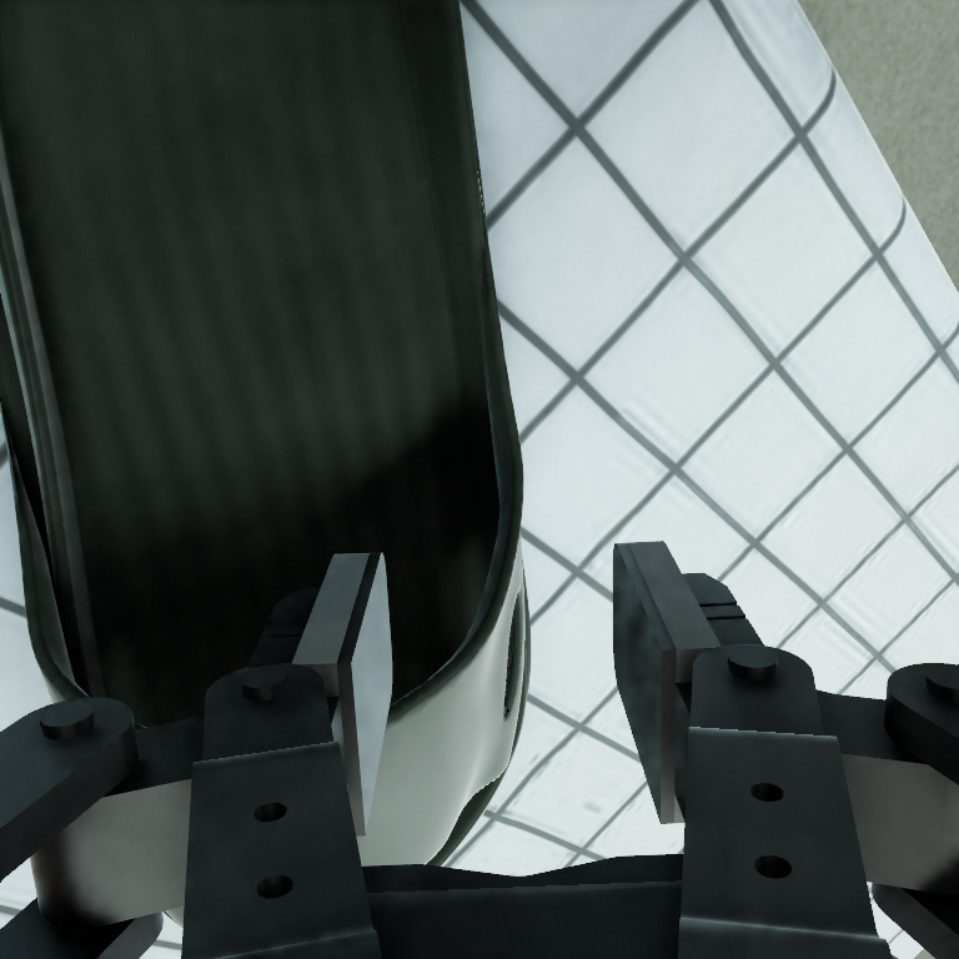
Question: What lateral and vertical jog brings the TCP onto the line toward the spot at (759,184)? Report lengths in centimetres. Roughly is fine. Answer in JSON. Count right and up as positive.
Answer: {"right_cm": 6, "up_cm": 5}

Question: How far left/right must the TCP travel to sit in line with the spot at (669,546)? Report lengths in centimetres. Roughly is fine. Answer in JSON. Positive means right.
Answer: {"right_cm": 5}

Question: How far off is the spot at (261,46) from the hand's fingertips? Report lengths in centimetres. Roughly is fine. Answer in JSON.
Answer: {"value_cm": 10}

Question: How far forward, along the gripper's axis, is the spot at (669,546) from the tips of the jaws? Report lengths in centimetres. Roughly is fine. Answer in JSON.
Answer: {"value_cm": 15}

Question: Compute the depth of the spot at (759,184) in camera coordinates. Report lengths in centimetres. Roughly is fine. Answer in JSON.
Answer: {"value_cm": 26}

